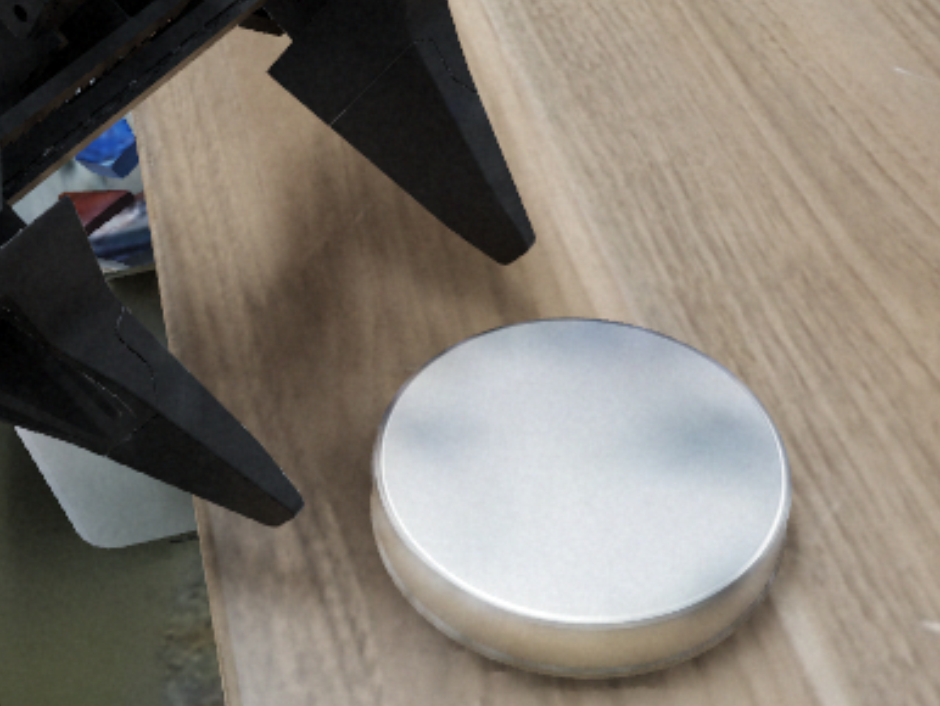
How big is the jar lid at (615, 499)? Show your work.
True span ≈ 7.9 cm
Opposite edges: (372, 487), (788, 508)
Span in the image = √((788 − 372)² + (508 − 487)²) = 417 px
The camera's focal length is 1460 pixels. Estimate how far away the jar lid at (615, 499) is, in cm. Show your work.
Depth = focal length × true span / span in the image = 1460 × 7.9 / 417 = 27.7 cm
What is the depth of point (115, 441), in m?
0.275
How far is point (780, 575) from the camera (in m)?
0.286
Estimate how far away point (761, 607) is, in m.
0.281
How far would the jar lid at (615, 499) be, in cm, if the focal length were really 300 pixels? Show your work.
Depth = focal length × true span / span in the image = 300 × 7.9 / 417 = 5.7 cm
